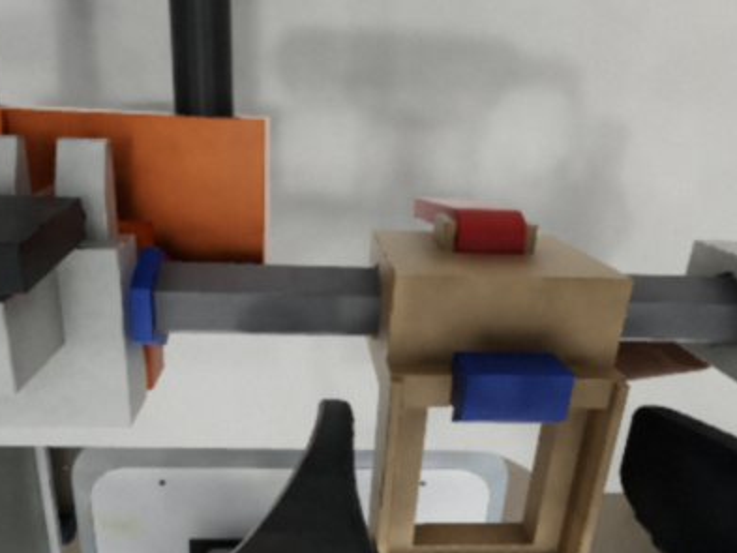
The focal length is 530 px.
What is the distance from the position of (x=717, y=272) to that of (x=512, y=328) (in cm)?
6.9

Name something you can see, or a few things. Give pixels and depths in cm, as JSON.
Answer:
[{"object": "crossbar", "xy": [293, 293], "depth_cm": 12.0}, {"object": "orange block", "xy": [6, 240], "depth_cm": 7.9}]

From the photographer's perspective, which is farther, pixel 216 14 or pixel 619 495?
pixel 619 495

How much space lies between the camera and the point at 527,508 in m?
0.136

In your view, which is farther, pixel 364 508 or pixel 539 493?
pixel 364 508

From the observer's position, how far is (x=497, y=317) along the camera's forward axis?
11.2 centimetres

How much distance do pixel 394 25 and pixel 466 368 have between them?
0.502ft

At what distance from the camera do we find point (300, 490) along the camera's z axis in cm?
7.7

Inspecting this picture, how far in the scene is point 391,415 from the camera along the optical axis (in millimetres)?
109

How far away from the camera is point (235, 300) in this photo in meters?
0.118

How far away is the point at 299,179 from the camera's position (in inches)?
8.65

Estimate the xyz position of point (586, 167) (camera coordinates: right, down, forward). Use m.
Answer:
(0.093, -0.047, 0.232)

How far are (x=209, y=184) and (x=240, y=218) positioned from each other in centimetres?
1.1

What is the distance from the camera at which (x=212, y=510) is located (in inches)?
23.24

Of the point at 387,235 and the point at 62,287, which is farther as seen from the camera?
the point at 387,235

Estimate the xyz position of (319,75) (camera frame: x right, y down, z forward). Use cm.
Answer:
(-2.0, -8.0, 20.8)

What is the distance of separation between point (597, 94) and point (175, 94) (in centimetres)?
17.4

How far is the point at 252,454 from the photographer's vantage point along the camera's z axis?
0.578 meters
